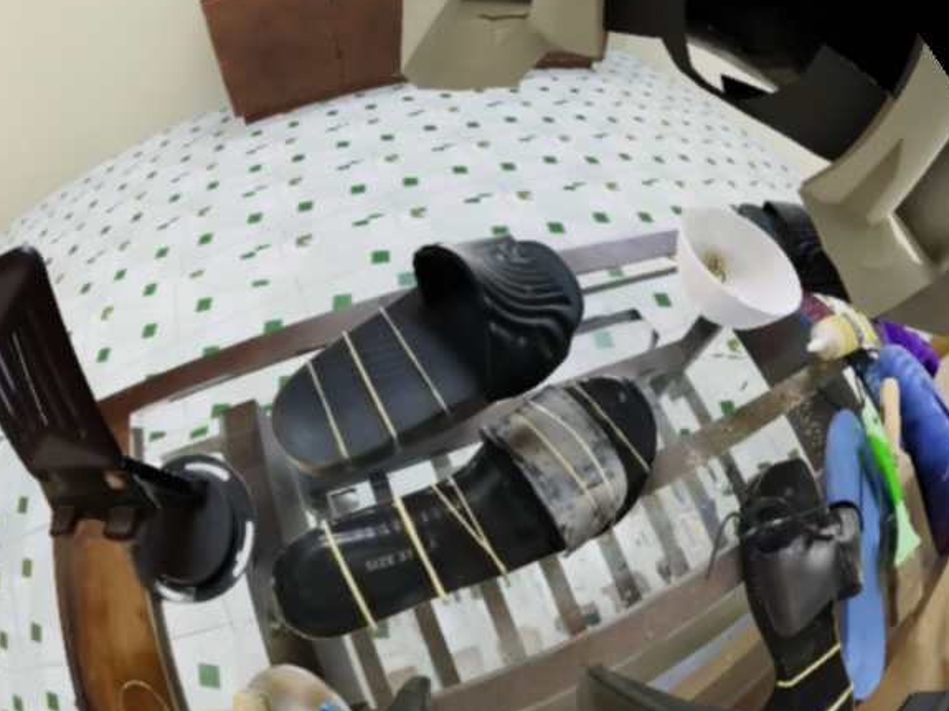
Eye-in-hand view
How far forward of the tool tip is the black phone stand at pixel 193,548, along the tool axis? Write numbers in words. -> One hundred thirty-six millimetres
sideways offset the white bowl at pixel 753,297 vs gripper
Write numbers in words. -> Two hundred sixty-four millimetres to the right
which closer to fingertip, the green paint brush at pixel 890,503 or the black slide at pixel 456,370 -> The black slide
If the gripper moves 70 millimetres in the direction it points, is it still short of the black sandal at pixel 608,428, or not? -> Yep
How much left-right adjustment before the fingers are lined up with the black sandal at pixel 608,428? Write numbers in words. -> Ninety-three millimetres to the right
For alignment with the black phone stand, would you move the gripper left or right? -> Left
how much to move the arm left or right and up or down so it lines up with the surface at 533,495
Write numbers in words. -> Forty millimetres to the right, then eight millimetres up
